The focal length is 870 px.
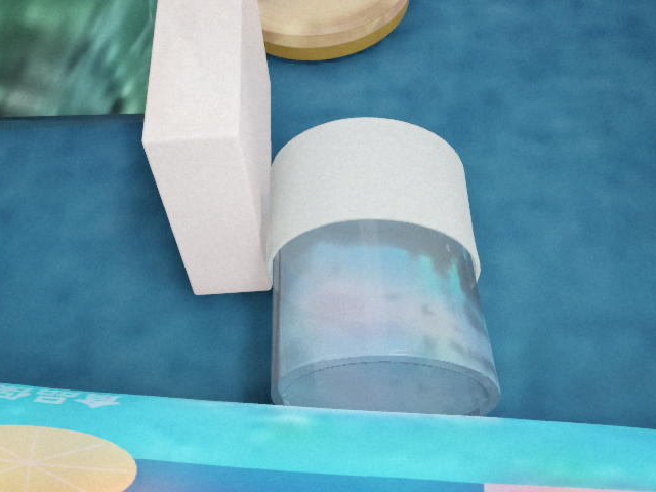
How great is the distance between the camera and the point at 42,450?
7.32 inches

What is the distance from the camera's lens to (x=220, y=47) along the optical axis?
22.6 cm

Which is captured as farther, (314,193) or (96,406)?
(314,193)

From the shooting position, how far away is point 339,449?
0.599ft

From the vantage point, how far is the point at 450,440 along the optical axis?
0.184 metres

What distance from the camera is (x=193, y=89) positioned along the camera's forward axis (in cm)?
21.7

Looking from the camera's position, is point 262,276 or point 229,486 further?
point 262,276

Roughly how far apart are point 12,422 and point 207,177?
0.075 meters

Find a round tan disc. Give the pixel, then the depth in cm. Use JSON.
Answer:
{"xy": [346, 50], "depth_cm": 31.9}

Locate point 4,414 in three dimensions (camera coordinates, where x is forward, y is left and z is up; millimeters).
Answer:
(193, 73, -38)

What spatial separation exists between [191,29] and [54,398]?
4.02 inches

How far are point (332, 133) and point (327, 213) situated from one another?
25 mm

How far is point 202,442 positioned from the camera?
0.609 ft

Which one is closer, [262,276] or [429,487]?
[429,487]

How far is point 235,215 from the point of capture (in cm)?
23.3

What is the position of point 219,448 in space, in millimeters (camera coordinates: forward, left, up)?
(184, 23, -43)

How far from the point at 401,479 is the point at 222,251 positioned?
9.4 centimetres

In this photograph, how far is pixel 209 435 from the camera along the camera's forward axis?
18.7 centimetres
